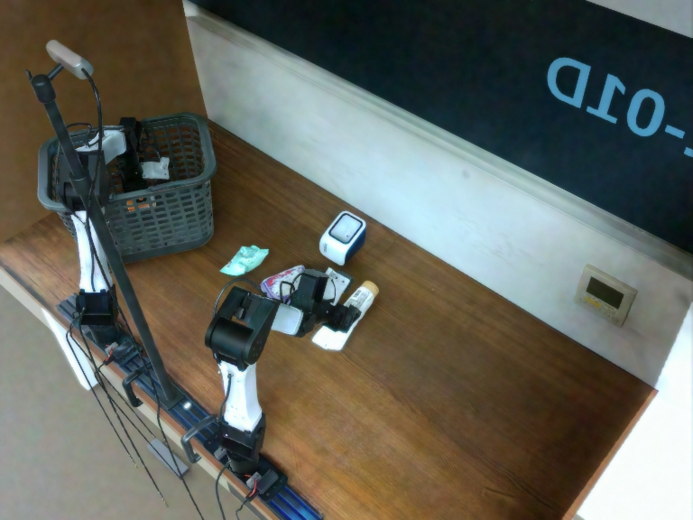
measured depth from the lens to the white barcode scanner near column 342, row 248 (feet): 6.4
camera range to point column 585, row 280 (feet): 5.4
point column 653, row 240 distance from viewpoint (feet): 4.9
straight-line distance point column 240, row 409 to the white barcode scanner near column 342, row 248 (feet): 2.2
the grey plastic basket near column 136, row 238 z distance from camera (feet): 6.7
